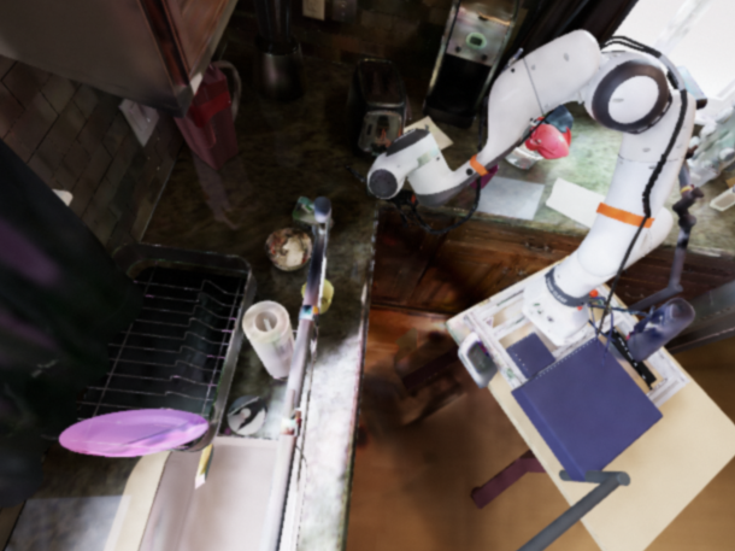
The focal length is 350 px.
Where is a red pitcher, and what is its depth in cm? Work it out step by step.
Position in the image: (218, 144)
Edge pixels: (195, 151), (240, 81)
Size in pixels = √((240 - 195)² + (151 - 81)²) = 83 px
Physical size ≈ 23.7 cm
Depth = focal length · physical size / size in pixels = 350 · 23.7 / 83 = 99.9 cm
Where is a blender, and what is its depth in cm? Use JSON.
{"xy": [282, 70], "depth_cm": 113.3}
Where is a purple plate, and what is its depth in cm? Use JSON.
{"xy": [112, 441], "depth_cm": 56.7}
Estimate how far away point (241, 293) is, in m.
0.888
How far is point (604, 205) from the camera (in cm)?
76.1
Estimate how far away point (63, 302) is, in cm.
60.9
